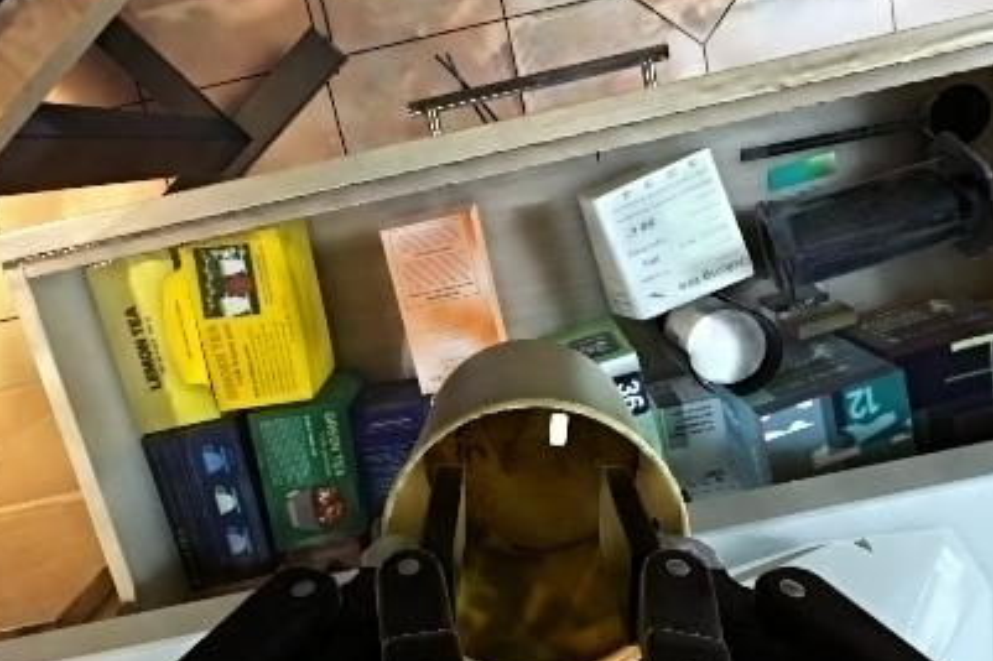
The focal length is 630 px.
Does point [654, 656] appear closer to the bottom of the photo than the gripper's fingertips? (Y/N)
Y
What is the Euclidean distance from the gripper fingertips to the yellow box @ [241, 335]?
371 millimeters
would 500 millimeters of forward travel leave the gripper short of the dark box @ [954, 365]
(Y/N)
N
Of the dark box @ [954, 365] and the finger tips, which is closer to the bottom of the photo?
the finger tips
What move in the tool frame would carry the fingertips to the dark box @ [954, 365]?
318 millimeters to the right, then 65 millimeters down, then 281 millimeters forward
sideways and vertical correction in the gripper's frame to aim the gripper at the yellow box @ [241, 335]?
201 millimeters to the left, then 51 millimeters down
